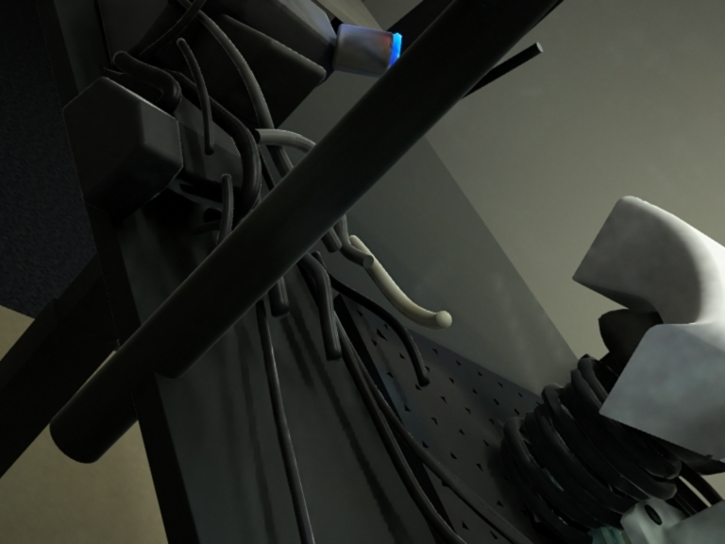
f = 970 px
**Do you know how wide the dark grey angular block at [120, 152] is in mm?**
52 mm

